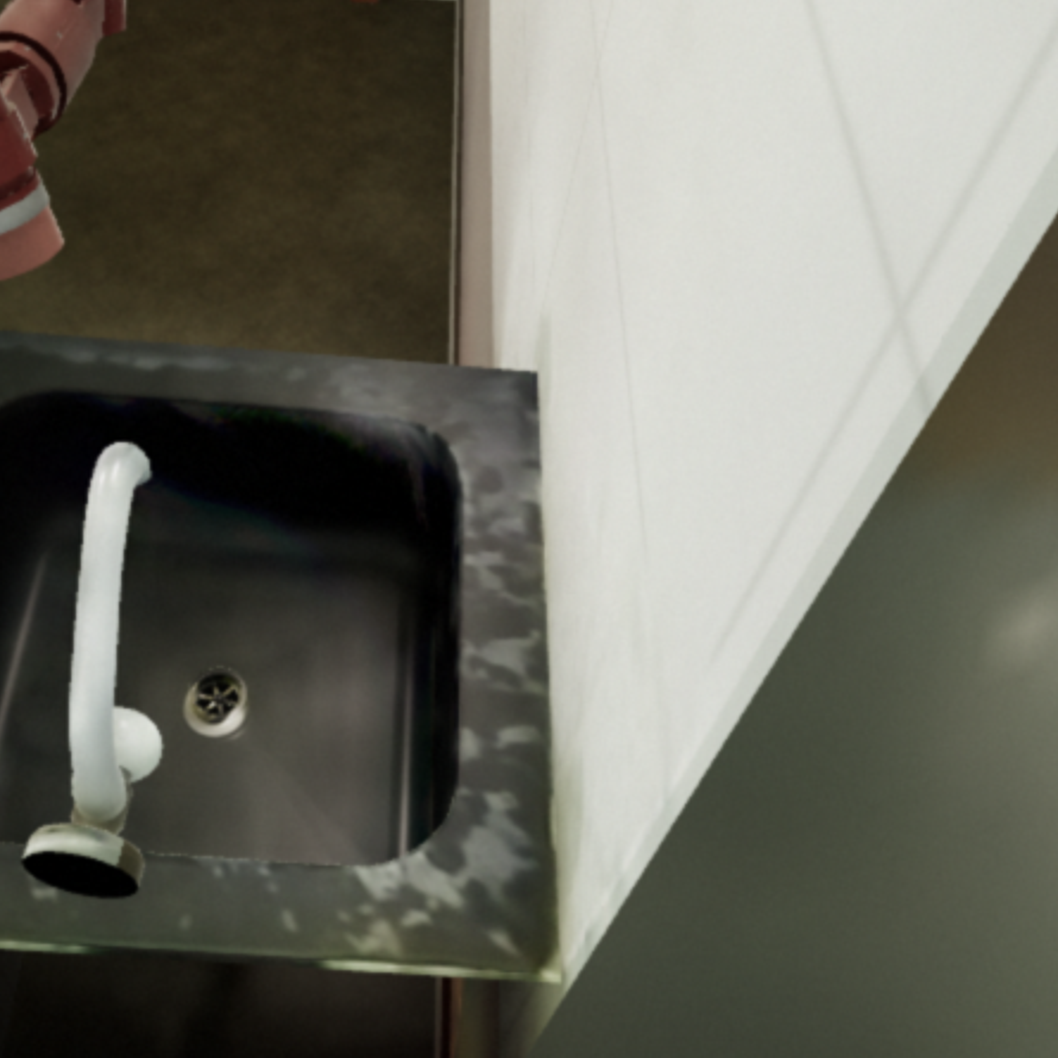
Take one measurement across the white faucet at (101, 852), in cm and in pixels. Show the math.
Real size ≈ 6.1 cm
Opposite edges: (71, 812), (133, 893)
Size in the image = √((133 - 71)² + (893 - 812)²) = 102 px
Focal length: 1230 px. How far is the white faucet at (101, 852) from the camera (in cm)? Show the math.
Distance = focal length · real size / size in the image = 1230 · 6.1 / 102 = 73.6 cm
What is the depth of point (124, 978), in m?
1.649
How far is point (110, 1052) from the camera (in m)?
1.594
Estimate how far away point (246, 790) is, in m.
1.144
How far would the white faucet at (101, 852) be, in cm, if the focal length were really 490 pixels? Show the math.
Distance = focal length · real size / size in the image = 490 · 6.1 / 102 = 29.3 cm
